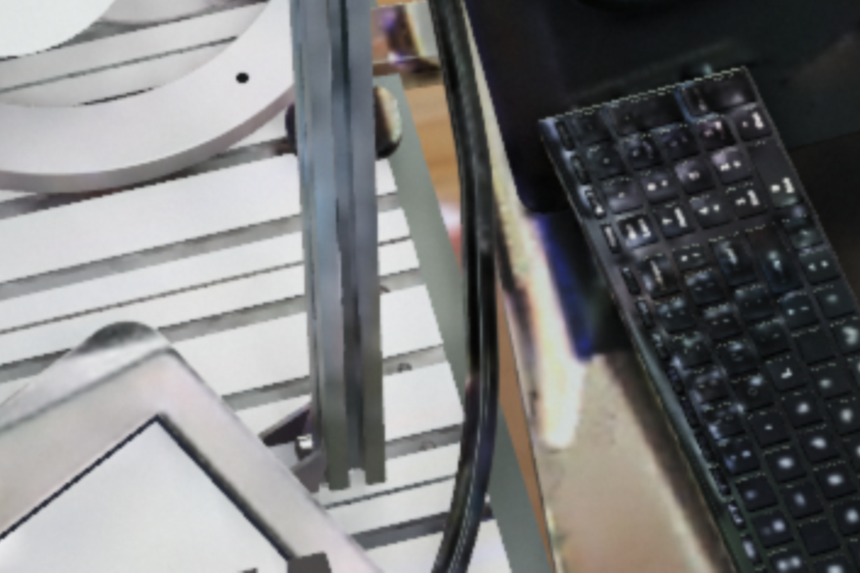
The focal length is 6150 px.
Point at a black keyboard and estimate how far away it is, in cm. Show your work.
Location: (656, 227)
Edges: (658, 395), (857, 301)
Size in pixels = √((857 - 658)² + (395 - 301)²) = 220 px
Real size ≈ 10.1 cm
Distance = focal length · real size / size in pixels = 6150 · 10.1 / 220 = 282.3 cm
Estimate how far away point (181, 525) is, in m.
2.625
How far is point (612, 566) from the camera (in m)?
2.686
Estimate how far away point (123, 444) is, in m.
2.643
